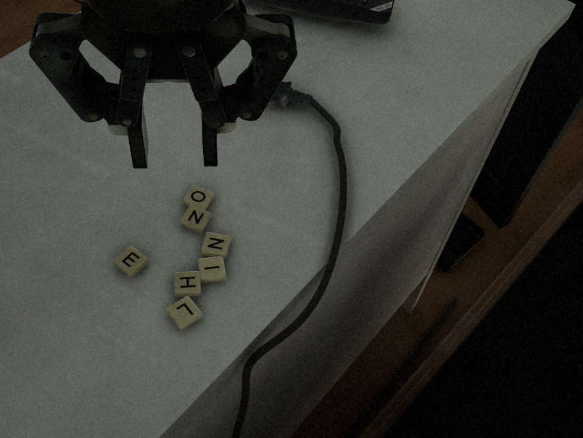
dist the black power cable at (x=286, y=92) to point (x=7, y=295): 28.5 cm
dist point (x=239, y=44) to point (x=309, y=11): 8.0 cm
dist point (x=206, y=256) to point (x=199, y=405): 11.2 cm
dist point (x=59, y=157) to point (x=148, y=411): 23.2 cm
